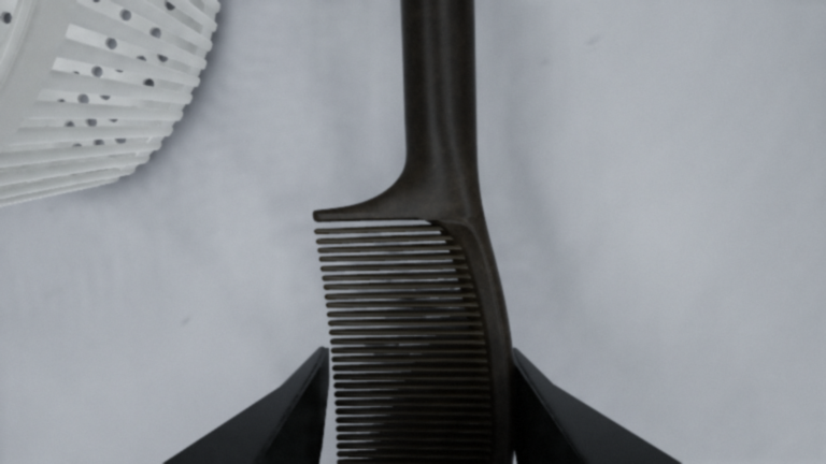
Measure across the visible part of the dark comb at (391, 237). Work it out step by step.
Actual span ≈ 4.1 cm
Edge pixels: (335, 243), (488, 228)
Apparent span = √((488 - 335)² + (243 - 228)²) = 154 px
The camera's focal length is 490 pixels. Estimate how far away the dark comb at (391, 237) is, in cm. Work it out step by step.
Distance = focal length × actual span / apparent span = 490 × 4.1 / 154 = 13.0 cm
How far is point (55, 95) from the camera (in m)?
0.179
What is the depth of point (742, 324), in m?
0.201
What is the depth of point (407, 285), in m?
0.132
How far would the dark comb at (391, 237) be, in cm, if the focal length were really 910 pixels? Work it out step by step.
Distance = focal length × actual span / apparent span = 910 × 4.1 / 154 = 24.2 cm
